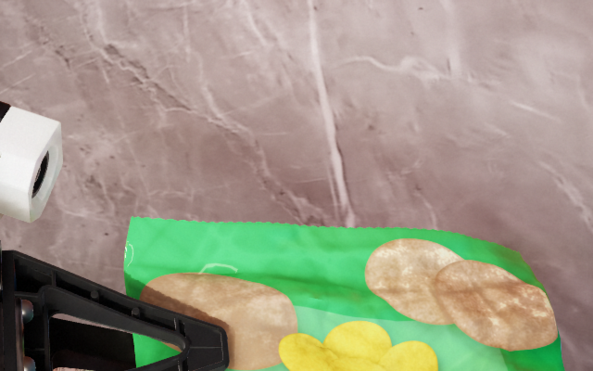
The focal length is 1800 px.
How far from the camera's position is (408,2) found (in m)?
0.965

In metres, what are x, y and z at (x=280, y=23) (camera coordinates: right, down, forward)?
(-0.009, -0.086, 0.958)

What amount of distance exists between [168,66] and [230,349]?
35.6 cm

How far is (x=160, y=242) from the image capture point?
63.4 cm

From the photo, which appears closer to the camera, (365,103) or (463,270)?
(463,270)

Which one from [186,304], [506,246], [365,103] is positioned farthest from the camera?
[365,103]

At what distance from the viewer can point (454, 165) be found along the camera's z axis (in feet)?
2.947

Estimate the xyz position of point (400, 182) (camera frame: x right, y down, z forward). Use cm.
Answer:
(5.2, -0.2, 89.3)

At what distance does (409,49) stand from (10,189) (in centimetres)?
35.1

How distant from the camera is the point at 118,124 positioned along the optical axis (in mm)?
922

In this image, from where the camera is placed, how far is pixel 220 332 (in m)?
0.608

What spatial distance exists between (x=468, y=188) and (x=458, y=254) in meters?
0.233

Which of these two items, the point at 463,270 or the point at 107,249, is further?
the point at 107,249

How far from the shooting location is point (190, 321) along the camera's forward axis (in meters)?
0.608

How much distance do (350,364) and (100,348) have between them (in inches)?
3.47

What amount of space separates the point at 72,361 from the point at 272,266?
0.079 m

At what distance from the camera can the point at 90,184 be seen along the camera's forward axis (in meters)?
0.901

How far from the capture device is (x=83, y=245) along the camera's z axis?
0.880m

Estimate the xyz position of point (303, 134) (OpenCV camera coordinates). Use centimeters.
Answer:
(0.4, -2.6, 91.4)

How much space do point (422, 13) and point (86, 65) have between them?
7.12 inches

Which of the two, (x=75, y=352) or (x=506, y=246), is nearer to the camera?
(x=75, y=352)

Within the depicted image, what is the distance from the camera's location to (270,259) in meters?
0.637

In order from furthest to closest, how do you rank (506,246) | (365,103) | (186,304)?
(365,103), (506,246), (186,304)
